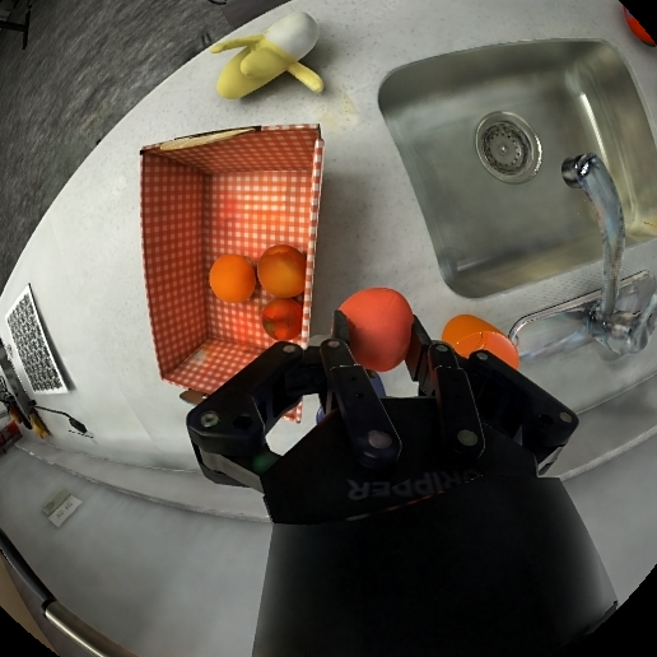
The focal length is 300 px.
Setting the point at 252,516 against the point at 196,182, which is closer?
the point at 196,182

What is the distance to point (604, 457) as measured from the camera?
23.9 cm

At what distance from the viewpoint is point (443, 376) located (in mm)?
99

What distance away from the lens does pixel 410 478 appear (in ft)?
0.224

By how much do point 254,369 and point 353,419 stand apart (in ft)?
0.138

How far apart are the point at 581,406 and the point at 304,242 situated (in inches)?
17.46

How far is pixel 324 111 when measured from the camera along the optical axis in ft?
0.818

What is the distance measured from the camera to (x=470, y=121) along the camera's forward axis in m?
0.334

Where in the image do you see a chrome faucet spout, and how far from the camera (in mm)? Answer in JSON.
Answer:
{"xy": [597, 185], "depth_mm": 110}

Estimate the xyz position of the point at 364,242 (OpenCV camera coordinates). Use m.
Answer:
(0.038, -0.088, 0.298)

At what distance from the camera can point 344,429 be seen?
0.278ft

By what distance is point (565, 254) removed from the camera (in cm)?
32.4

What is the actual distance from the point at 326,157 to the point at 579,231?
1.378 ft

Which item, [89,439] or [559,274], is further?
[89,439]

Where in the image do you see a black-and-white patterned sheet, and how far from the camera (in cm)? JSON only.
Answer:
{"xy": [40, 381], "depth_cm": 61.3}

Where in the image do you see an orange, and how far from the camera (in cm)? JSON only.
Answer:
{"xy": [231, 269], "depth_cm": 30.1}

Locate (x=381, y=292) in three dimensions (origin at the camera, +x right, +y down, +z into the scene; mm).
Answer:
(28, -19, 152)

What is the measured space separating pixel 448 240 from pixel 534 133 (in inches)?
9.40

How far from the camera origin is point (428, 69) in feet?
0.763

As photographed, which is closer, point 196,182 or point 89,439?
point 196,182
